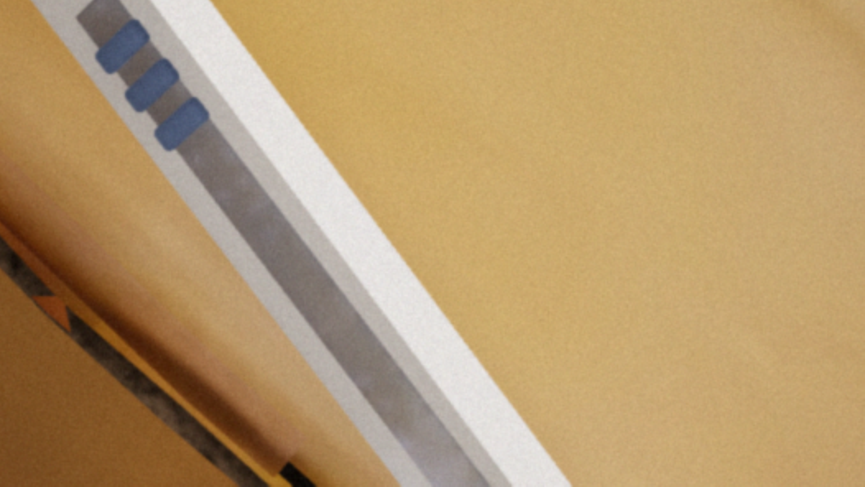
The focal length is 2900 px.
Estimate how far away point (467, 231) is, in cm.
43.9
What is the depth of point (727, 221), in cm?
45.5
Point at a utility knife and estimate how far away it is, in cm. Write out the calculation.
Position in the image: (204, 66)
Edge pixels: (240, 272), (350, 190)
Size in the image = sqrt((350 - 240)**2 + (272 - 190)**2) = 137 px
Actual size ~ 2.0 cm
Distance = focal length * actual size / size in the image = 2900 * 2.0 / 137 = 42.3 cm
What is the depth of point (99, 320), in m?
0.416
